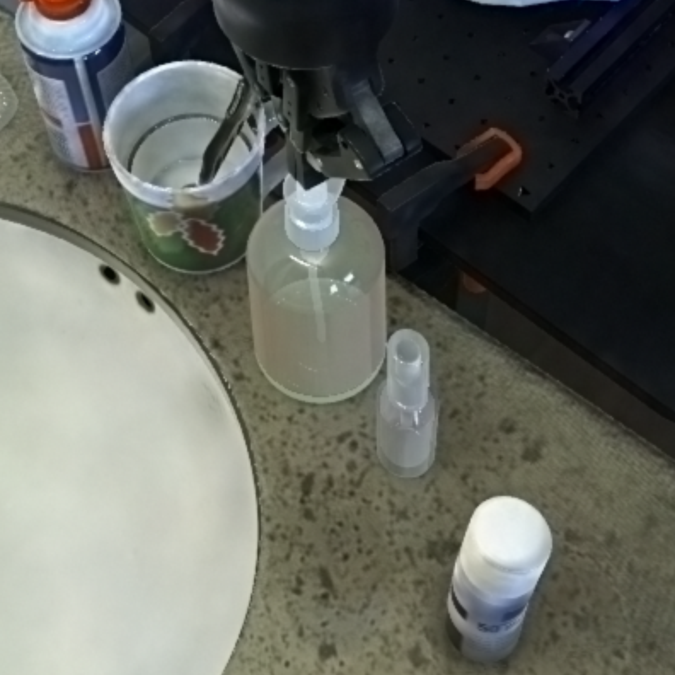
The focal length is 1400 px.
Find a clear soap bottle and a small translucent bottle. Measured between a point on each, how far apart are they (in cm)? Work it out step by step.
Clear soap bottle: pixel (336, 314), depth ≈ 71.6 cm
Small translucent bottle: pixel (406, 437), depth ≈ 72.1 cm
Gap in the image plane ≈ 7.4 cm
Depth gap = 72.1 - 71.6 = 0.5 cm
Distance = √(gap in the image plane² + depth gap²) = √(7.4² + 0.5²) = 7.4 cm
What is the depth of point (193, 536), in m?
0.87
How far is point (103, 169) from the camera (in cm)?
91.0
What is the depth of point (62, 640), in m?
0.88
